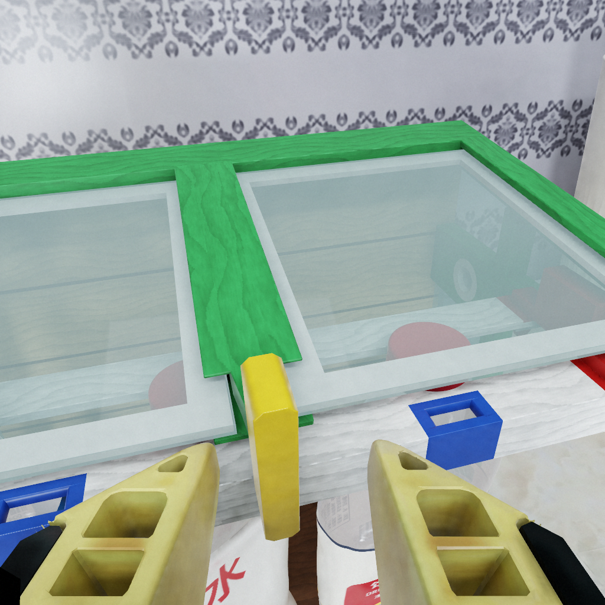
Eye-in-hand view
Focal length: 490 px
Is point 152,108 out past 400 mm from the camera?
yep
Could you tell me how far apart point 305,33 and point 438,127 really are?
approx. 318 mm
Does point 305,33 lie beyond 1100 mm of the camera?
nope
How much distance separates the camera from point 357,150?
approx. 239 mm
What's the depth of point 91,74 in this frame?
approx. 494 mm
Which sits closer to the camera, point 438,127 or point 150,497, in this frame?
point 150,497
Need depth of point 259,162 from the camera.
approx. 230 mm
